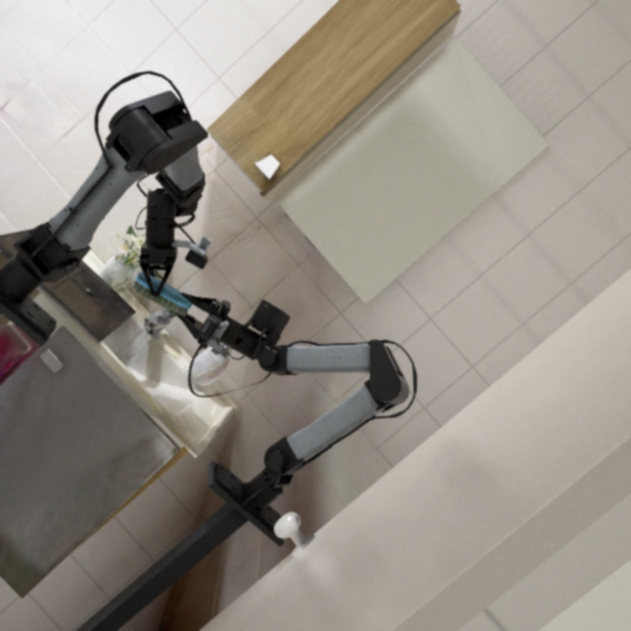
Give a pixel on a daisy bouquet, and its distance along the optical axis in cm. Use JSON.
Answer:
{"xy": [141, 241], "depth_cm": 150.0}

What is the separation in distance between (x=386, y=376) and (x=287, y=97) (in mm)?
690

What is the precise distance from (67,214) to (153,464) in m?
0.537

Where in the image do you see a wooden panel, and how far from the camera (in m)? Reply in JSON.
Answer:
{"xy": [343, 64], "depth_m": 1.422}

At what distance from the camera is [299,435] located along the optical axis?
1256mm

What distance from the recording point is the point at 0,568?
1.301 meters

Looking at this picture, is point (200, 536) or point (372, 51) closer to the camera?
point (200, 536)

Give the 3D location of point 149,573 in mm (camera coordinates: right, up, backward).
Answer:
(-348, -539, -1311)

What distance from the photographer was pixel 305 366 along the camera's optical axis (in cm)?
128.9

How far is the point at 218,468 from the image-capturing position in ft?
4.128

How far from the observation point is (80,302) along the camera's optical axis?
1.326 metres

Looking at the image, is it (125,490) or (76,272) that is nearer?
(125,490)

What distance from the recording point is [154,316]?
1477 millimetres

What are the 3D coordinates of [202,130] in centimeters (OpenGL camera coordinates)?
(-18.0, 29.5, -100.0)

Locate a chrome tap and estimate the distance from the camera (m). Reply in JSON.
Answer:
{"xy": [163, 320], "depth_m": 1.510}

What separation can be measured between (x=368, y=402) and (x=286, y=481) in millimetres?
252

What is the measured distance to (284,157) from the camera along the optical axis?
1451 millimetres

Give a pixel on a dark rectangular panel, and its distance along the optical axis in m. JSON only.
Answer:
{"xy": [104, 308], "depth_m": 1.399}

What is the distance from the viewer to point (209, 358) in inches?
60.04

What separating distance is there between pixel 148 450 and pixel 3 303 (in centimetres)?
41.3
